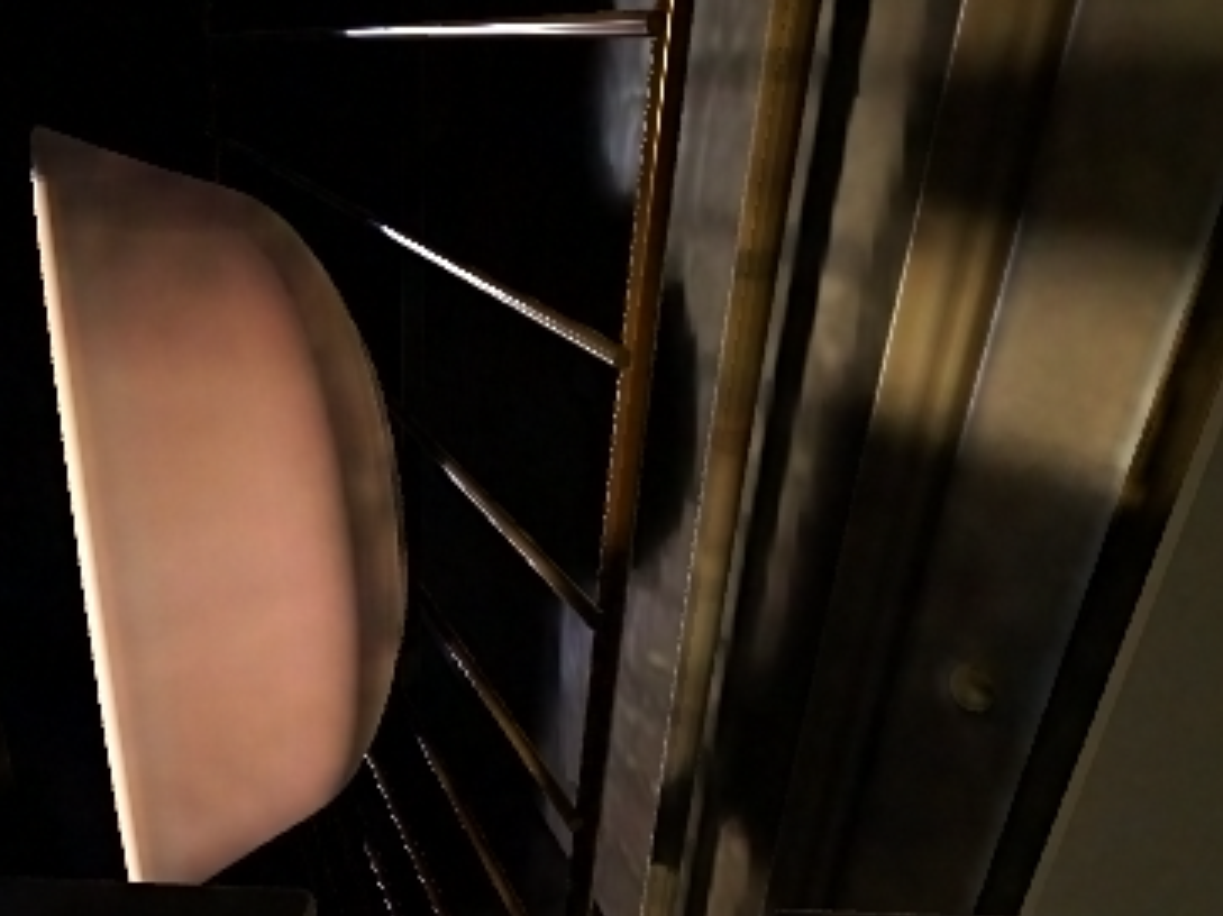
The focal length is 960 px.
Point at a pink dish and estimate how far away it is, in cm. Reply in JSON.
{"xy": [166, 402], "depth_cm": 10.4}
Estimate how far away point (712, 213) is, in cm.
20.1
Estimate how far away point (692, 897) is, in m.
0.245
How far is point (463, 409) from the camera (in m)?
0.355
